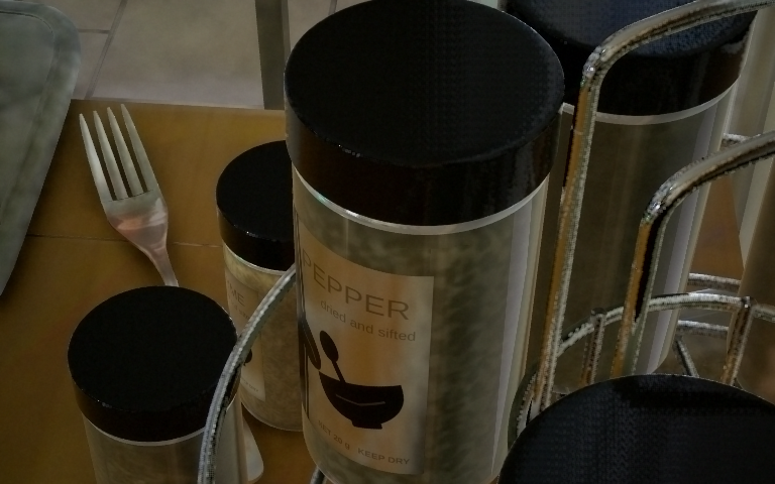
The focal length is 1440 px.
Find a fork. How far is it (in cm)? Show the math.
Pixel: (144, 220)
Edge pixels: (104, 210), (159, 187)
Span in pixels = sqrt((159 - 104)**2 + (210 - 187)**2) = 60 px
Actual span ~ 2.3 cm
Depth = focal length * actual span / span in pixels = 1440 * 2.3 / 60 = 55.2 cm
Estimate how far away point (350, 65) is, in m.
0.228
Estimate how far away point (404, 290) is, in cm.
23.0
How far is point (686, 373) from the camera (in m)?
0.304
